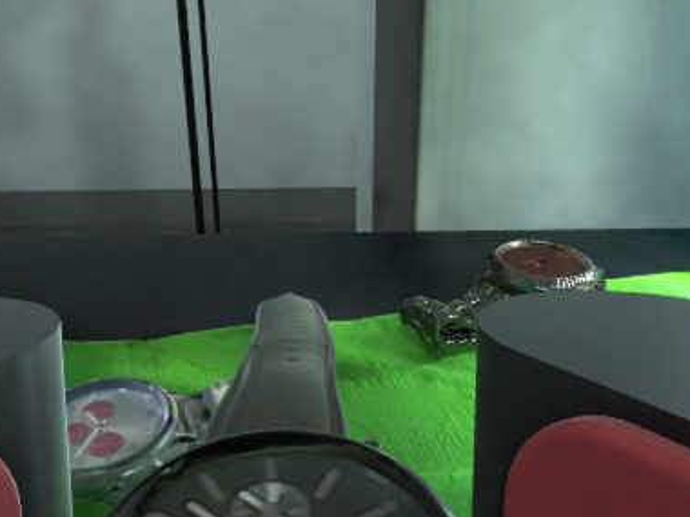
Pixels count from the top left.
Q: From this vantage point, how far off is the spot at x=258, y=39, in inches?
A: 71.1 inches
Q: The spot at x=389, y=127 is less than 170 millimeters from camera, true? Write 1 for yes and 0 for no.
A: 0
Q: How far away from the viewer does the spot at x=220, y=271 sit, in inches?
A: 12.6 inches
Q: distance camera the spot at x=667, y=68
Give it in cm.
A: 38.1 centimeters
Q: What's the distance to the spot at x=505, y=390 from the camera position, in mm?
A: 57 millimeters
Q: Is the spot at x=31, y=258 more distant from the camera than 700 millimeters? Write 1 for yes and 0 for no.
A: 0
